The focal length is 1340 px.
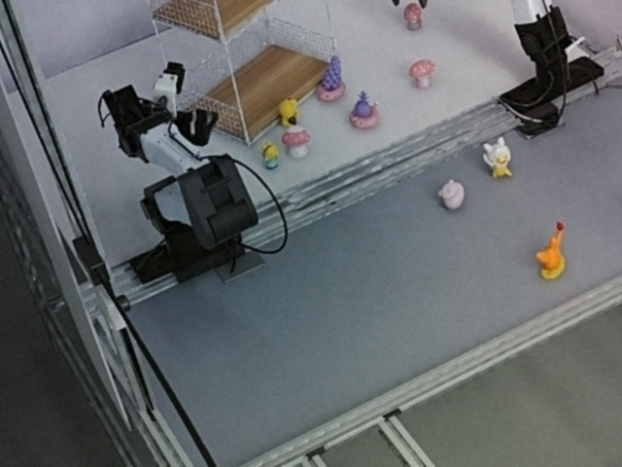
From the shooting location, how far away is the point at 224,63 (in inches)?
114.44

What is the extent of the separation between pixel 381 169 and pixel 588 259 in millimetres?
451

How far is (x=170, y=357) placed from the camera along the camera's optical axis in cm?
224.2

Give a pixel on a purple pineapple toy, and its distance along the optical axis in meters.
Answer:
(368, 120), 2.627 meters

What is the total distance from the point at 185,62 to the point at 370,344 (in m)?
1.004

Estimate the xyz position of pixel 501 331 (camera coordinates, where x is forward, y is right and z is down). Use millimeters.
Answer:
(2166, 309, 158)

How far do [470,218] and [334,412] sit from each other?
0.494m

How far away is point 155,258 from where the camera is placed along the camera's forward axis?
2397mm

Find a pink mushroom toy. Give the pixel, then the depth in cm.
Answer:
[424, 68], 268.2 cm

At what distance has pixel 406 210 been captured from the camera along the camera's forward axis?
2.434 m

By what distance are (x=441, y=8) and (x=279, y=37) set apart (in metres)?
0.362

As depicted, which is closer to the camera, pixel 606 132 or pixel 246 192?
pixel 246 192

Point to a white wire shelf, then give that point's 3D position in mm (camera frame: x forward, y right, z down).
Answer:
(262,74), at (2822, -102, -336)

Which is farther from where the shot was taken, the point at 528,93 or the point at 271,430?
the point at 528,93

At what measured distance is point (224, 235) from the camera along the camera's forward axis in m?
2.096

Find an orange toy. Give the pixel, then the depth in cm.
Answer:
(552,257), 222.5 cm

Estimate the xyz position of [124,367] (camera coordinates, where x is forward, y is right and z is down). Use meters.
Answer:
(2.090, -0.292, 0.210)

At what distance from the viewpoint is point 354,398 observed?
2.107m

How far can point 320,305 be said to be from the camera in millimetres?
2279

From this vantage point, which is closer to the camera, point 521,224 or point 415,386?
point 415,386

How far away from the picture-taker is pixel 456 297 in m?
2.243
